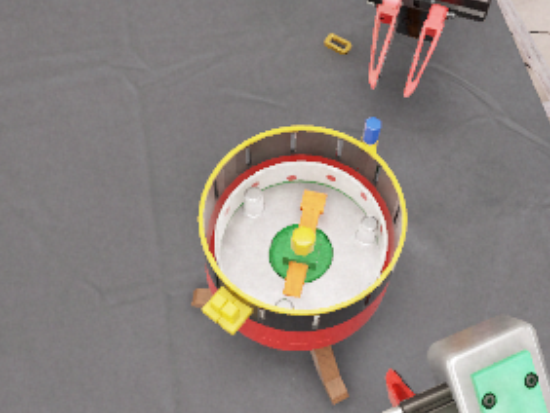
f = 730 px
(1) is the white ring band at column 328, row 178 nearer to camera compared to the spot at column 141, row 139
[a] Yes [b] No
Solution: a
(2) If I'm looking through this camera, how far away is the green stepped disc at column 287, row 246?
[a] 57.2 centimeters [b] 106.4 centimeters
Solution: a
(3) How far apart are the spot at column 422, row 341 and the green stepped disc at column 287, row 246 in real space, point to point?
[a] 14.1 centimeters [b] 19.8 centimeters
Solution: b
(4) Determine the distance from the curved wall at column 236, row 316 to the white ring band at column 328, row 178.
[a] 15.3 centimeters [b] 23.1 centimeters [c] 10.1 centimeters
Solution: a
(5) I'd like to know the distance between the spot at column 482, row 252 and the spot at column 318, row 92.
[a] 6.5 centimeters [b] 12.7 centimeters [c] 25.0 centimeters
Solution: c
